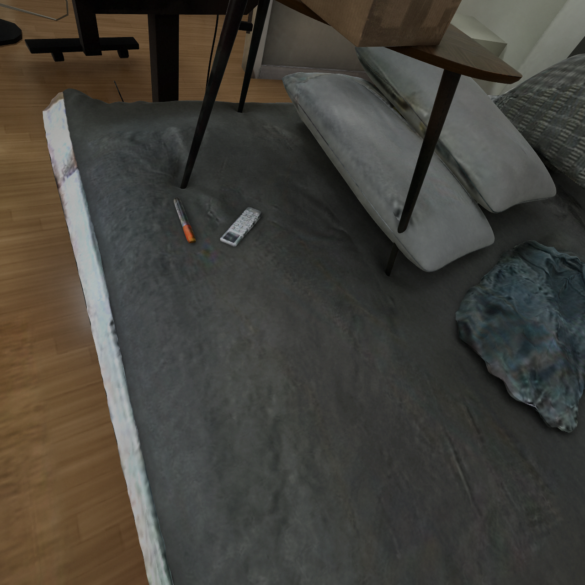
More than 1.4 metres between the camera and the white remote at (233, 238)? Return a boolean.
False
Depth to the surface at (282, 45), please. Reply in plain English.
Looks like 2.24 metres.
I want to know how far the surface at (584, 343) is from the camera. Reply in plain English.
Around 0.96 metres.
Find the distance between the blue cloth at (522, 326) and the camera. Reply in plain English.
The depth is 0.91 metres.
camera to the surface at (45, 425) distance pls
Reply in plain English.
About 0.98 metres.
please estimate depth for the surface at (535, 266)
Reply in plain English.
About 1.08 metres.
